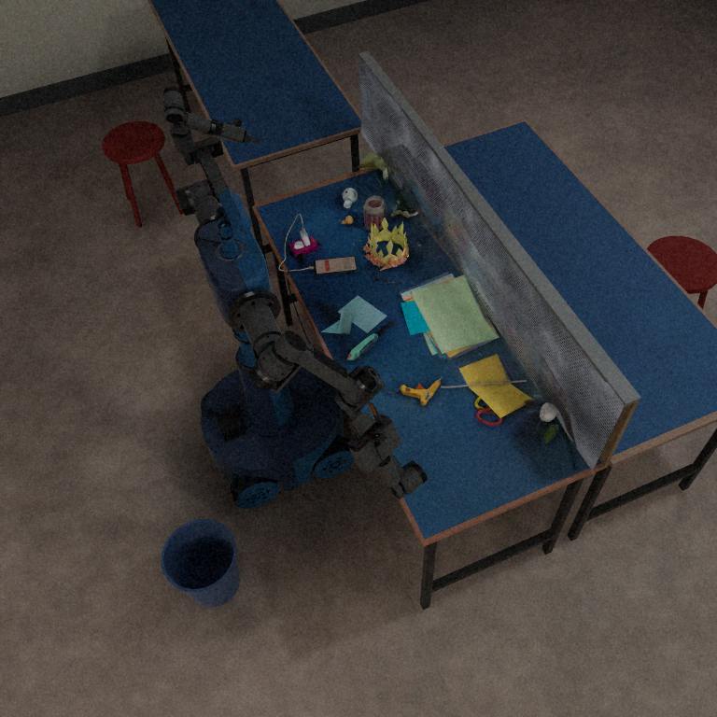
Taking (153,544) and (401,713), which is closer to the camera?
(401,713)

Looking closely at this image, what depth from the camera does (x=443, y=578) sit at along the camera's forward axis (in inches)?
105.60

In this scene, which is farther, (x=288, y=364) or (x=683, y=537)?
(x=683, y=537)

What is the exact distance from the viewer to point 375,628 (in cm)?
277.4

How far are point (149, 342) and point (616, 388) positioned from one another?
2.35 meters

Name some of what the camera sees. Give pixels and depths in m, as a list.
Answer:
- yellow paper crown (387,262): 2.805 m
- phone (323,264): 2.835 m
- yellow paper sheet (502,395): 2.450 m
- green paper sheet (462,307): 2.677 m

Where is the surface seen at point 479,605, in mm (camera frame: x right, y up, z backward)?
(456, -931, -2808)

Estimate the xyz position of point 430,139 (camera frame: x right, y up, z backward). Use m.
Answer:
(0.259, 0.785, -2.668)

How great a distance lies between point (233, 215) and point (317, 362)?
48.7 centimetres

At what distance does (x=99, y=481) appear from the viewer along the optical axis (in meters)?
3.18

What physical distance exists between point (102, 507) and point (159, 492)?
0.24 metres

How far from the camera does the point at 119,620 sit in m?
2.83

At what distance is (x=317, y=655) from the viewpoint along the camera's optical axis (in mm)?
2725

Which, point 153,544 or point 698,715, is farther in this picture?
point 153,544

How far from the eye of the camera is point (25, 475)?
3.21 metres

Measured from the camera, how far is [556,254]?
282.9cm

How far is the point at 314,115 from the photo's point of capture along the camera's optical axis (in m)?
3.40

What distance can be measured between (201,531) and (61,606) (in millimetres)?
638
